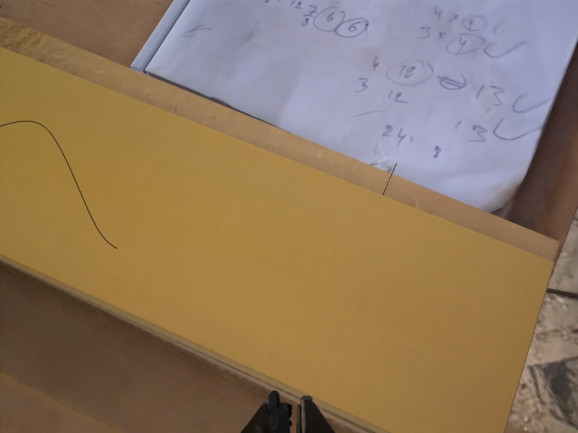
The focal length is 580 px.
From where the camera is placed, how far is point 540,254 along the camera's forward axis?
8.39 inches

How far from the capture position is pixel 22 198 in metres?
0.192

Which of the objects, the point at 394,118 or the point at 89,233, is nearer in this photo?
the point at 89,233

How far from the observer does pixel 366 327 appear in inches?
6.90

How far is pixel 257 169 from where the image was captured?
194 millimetres

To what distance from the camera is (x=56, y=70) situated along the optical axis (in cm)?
21.0

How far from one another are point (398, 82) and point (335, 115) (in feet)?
0.112

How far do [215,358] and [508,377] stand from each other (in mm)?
95

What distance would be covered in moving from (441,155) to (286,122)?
6.9cm

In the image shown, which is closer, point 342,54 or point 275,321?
point 275,321

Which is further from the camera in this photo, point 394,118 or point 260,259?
point 394,118

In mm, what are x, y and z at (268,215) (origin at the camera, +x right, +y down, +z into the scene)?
(-7, 0, 188)

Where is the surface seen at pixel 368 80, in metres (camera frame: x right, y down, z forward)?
(0.036, -0.062, 0.263)

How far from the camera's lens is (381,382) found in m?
0.169

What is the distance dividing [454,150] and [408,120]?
0.077 feet

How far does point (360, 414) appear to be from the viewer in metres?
0.167

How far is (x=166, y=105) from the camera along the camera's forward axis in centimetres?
23.8
